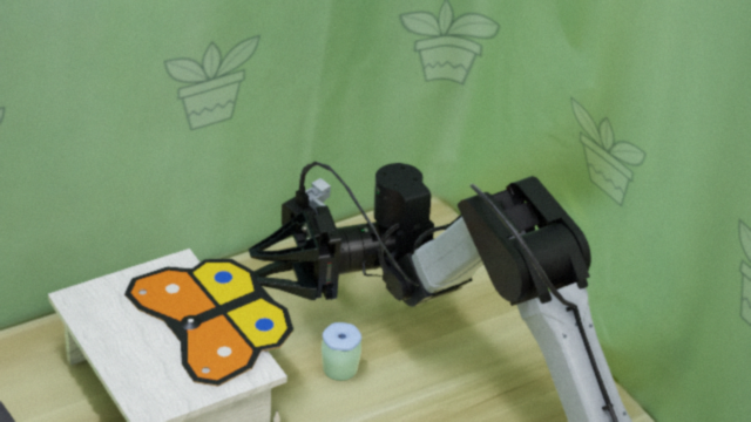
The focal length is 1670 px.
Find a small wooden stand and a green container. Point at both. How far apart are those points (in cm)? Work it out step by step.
Small wooden stand: at (117, 333), depth ≈ 191.2 cm
Green container: at (350, 362), depth ≈ 199.5 cm
Gap in the image plane ≈ 26.9 cm
Depth gap = 199.5 − 191.2 = 8.3 cm
Straight-line distance = √(gap in the image plane² + depth gap²) = √(26.9² + 8.3²) = 28.2 cm
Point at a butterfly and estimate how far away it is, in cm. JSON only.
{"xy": [238, 319], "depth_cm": 193.3}
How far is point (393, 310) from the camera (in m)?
2.121
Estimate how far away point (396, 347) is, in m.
2.068
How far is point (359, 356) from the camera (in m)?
2.007
